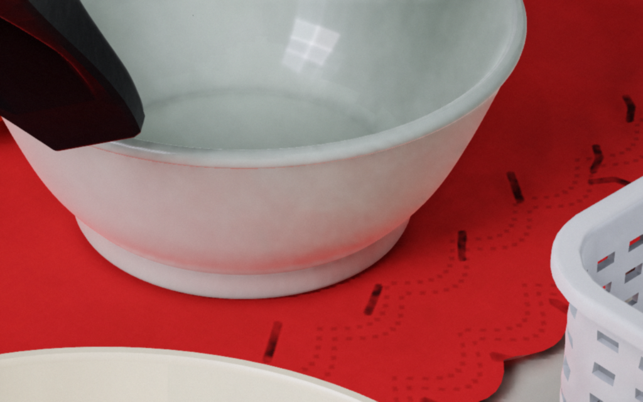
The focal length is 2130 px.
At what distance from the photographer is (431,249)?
500 mm

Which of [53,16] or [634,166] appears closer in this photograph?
[53,16]

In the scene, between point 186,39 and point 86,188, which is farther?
point 186,39

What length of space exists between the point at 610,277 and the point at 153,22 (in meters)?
0.191

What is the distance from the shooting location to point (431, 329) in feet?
1.558

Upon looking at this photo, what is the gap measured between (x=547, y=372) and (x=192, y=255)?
82mm

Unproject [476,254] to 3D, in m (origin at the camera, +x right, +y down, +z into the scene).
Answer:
(0.036, 0.013, 0.499)

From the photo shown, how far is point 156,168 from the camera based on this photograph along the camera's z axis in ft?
1.433

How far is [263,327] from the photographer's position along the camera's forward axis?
47.2cm

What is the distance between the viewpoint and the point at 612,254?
37.7 cm

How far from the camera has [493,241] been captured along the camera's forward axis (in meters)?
0.503

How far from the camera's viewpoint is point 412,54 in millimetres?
524

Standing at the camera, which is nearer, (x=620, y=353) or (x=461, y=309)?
(x=620, y=353)

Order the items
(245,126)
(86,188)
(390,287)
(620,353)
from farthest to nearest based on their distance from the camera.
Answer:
(245,126) > (390,287) > (86,188) > (620,353)

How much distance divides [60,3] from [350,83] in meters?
0.167

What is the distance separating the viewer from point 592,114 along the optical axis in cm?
55.1

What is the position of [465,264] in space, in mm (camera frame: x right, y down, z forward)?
(34, 15, 496)

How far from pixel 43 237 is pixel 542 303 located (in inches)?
4.63

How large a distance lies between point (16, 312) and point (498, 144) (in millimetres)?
135

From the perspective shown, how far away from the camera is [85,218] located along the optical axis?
471 millimetres

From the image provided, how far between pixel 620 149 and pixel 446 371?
10.2cm

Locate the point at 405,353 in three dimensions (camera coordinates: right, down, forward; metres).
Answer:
(0.019, 0.033, 0.467)

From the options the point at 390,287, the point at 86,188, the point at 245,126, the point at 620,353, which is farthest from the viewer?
the point at 245,126
